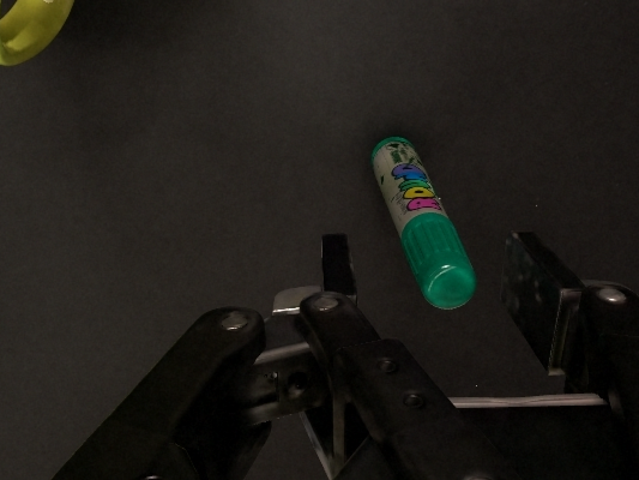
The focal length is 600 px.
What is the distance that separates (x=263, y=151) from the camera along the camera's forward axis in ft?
0.868

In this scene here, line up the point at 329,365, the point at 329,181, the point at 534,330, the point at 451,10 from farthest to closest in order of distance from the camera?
the point at 329,181 > the point at 451,10 > the point at 534,330 > the point at 329,365

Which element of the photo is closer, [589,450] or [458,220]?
[589,450]

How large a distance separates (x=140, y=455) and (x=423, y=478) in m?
0.039

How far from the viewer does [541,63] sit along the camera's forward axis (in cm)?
25.1

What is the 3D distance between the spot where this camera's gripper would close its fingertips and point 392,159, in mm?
76

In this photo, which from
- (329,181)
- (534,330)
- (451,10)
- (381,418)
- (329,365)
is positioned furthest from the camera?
(329,181)

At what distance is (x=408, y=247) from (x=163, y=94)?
0.444 feet

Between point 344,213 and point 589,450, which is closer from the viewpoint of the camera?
point 589,450

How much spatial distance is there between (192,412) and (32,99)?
0.686 ft

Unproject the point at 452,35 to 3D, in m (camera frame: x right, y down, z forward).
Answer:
(0.055, -0.084, 0.245)

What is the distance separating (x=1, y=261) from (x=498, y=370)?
256mm

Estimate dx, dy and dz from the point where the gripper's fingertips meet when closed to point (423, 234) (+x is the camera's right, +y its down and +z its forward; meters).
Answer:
(0.002, -0.008, 0.004)

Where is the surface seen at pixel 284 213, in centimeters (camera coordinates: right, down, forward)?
(-1.6, -1.3, 27.7)

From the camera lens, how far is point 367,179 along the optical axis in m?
0.271

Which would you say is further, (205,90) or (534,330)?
(205,90)

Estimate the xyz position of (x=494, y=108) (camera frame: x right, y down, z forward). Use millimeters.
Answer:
(75, -57, 258)

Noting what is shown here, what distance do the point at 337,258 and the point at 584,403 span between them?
2.69 inches

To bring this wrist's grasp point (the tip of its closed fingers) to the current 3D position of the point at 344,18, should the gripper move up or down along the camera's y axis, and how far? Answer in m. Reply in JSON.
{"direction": "up", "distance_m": 0.096}

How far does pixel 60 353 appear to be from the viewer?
0.307m

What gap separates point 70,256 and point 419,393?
0.239 meters

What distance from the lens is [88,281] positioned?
290 millimetres

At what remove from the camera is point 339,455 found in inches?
4.10

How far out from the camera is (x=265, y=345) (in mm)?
117

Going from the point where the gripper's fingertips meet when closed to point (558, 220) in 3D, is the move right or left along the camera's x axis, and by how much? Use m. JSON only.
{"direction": "right", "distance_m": 0.083}

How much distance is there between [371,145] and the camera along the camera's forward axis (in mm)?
264

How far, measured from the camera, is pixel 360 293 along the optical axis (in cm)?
29.6
